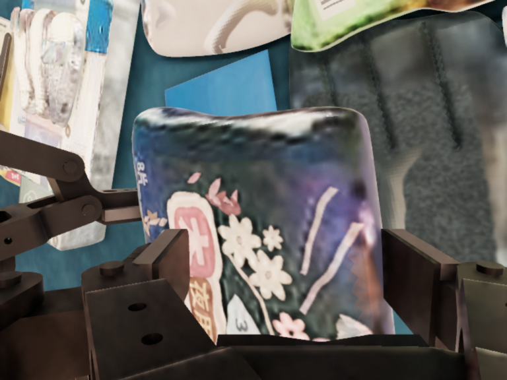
**What translation of the gripper, in its own frame, lands the fingertips on pixel (262, 56)? Give it in millimetres. Digits only. Use signs: + is right and down and forward.**
(-4, -99, 153)

**What translation of the gripper, in its own frame, lands the fingertips on pixel (285, 78)? Give it in millimetres. Digits only. Use signs: + is right and down and forward.**
(13, -84, 156)

**What translation of the gripper, in its own frame, lands the fingertips on pixel (449, 31)? Give it in millimetres. Digits only. Use signs: + is right and down and forward.**
(99, -99, 93)

